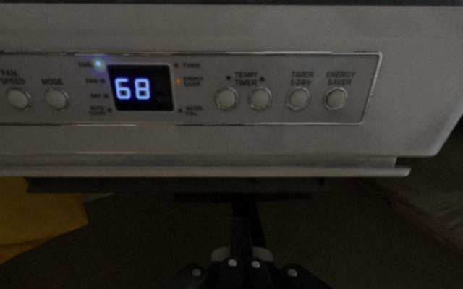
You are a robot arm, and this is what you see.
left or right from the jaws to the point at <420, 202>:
right
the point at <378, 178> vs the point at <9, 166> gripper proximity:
the point at <9, 166>
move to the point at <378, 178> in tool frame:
right: 208 millimeters, down: 34 millimeters and forward: 155 millimeters
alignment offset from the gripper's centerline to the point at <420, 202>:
right: 268 millimeters and down: 67 millimeters
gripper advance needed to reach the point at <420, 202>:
144 millimeters
